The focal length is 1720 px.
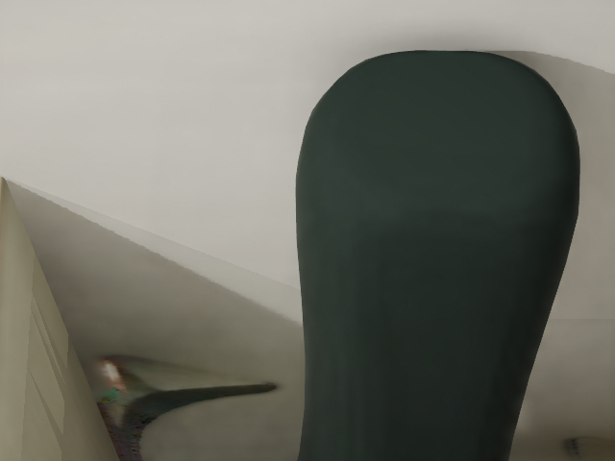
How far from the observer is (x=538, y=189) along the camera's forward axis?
62.2 cm

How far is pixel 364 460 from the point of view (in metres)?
0.780

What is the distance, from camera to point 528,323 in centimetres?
68.4

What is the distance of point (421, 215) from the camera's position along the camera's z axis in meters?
0.619

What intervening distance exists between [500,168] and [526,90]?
0.108 ft

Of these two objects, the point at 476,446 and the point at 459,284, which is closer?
the point at 459,284

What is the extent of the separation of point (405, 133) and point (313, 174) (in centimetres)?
3.7

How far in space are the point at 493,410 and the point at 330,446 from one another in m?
0.085

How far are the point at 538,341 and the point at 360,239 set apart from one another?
0.410 ft

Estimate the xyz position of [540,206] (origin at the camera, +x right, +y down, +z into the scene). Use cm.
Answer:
(8.4, -0.9, 62.3)

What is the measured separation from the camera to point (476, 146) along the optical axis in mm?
626

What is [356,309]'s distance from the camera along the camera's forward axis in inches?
26.28

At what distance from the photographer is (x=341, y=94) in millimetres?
634

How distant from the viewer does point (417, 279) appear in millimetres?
645

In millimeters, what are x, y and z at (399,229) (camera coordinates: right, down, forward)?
(33, -1, 623)

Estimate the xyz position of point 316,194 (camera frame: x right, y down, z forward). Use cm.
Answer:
(0.3, -1.3, 63.2)

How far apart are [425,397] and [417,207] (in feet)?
0.433

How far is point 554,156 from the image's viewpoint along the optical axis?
62.6 centimetres

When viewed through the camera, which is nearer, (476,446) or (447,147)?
(447,147)

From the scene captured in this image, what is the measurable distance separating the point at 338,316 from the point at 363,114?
0.091 metres

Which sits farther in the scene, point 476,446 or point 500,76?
point 476,446
